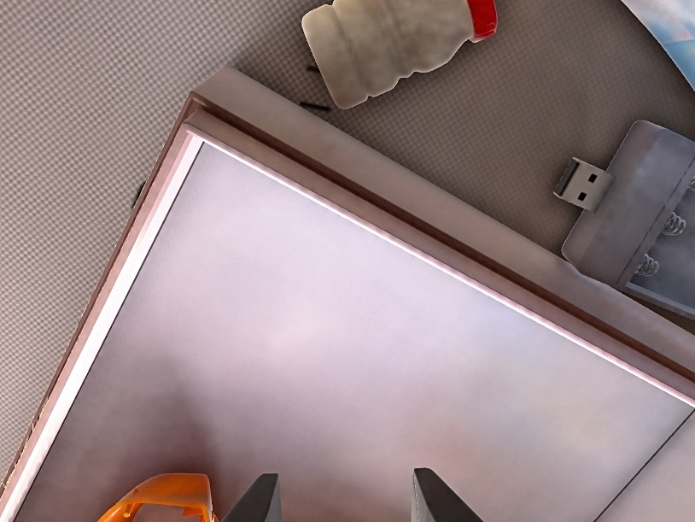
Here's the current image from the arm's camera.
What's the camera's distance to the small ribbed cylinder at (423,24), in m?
Somewhere near 0.157 m.

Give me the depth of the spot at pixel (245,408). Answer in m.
About 0.220 m.

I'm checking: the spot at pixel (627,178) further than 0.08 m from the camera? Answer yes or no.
yes

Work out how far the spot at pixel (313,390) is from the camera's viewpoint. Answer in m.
About 0.219 m from the camera.

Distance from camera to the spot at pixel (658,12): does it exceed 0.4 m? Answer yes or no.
no

